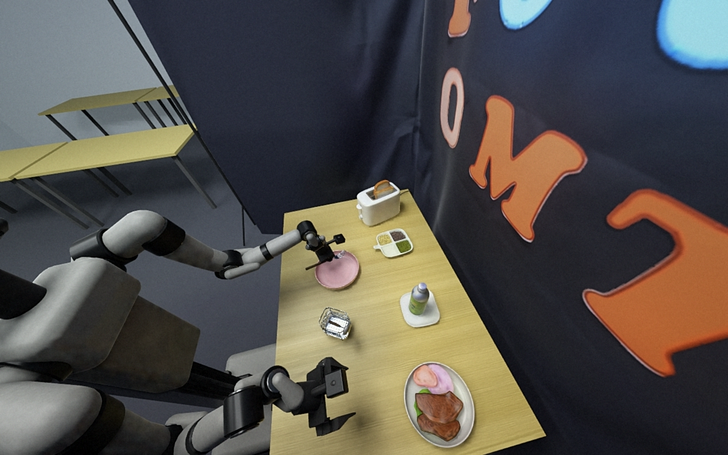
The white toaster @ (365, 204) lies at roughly 111.1cm from the camera.
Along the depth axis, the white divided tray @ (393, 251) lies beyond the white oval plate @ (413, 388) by 37.4cm.
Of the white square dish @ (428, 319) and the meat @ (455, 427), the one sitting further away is the white square dish.
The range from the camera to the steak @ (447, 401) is 67.7cm.
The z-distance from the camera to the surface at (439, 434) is 62.8cm.
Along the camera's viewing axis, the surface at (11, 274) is 37.2cm out.
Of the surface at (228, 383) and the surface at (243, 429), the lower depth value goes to the surface at (243, 429).
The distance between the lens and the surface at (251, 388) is 40.9cm.
